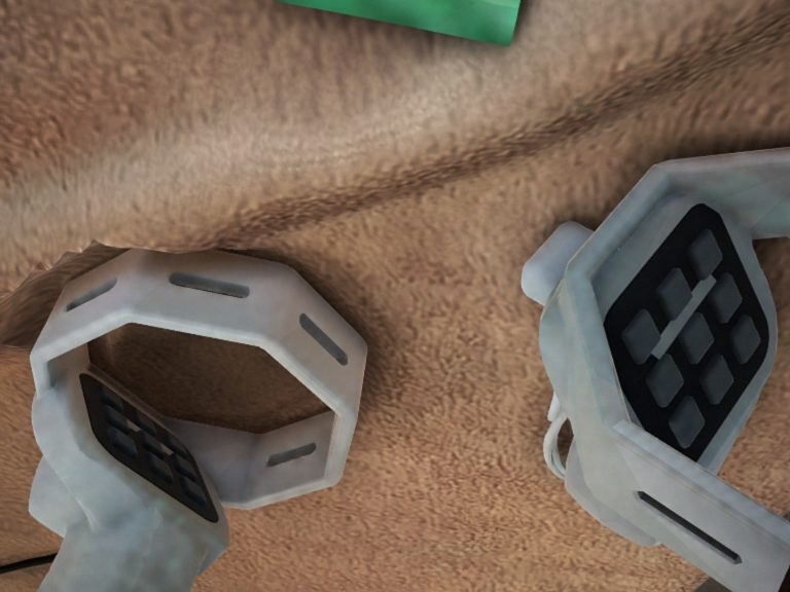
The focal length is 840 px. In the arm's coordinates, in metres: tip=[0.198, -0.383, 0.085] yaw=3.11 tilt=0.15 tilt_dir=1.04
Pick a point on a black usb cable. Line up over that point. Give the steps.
Black usb cable: at (22, 565)
Going straight down, the gripper lands: above the image
Gap right in the image ≈ -0.167 m
Gap up in the image ≈ -0.271 m
Image right, in the arm's axes = (cos(yaw), sin(yaw)) = (cos(3.11), sin(3.11)) = (-1.000, 0.032)
Image up, in the arm's axes = (-sin(yaw), cos(yaw)) = (-0.032, -1.000)
Move = gap right · image right + gap up · image up = -0.167 · (-1.000, 0.032) + (-0.271) · (-0.032, -1.000) = (0.176, 0.266) m
New position = tip + move = (0.198, -0.383) + (0.176, 0.266) = (0.374, -0.117) m
Length of the move = √(0.176² + 0.266²) = 0.319 m
Lined up to begin with (within 0.02 m)? 0.319 ≥ 0.02, so no
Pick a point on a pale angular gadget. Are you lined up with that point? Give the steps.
Pale angular gadget: at (149, 468)
Going straight down, the gripper lands: above the image
Gap right in the image ≈ -0.070 m
Gap up in the image ≈ -0.129 m
Image right, in the arm's axes = (cos(yaw), sin(yaw)) = (cos(3.11), sin(3.11)) = (-1.000, 0.032)
Image up, in the arm's axes = (-sin(yaw), cos(yaw)) = (-0.032, -1.000)
Move = gap right · image right + gap up · image up = -0.070 · (-1.000, 0.032) + (-0.129) · (-0.032, -1.000) = (0.074, 0.127) m
New position = tip + move = (0.198, -0.383) + (0.074, 0.127) = (0.272, -0.256) m
Length of the move = √(0.074² + 0.127²) = 0.147 m
Lined up (within 0.02 m)? 0.147 ≥ 0.02, so no
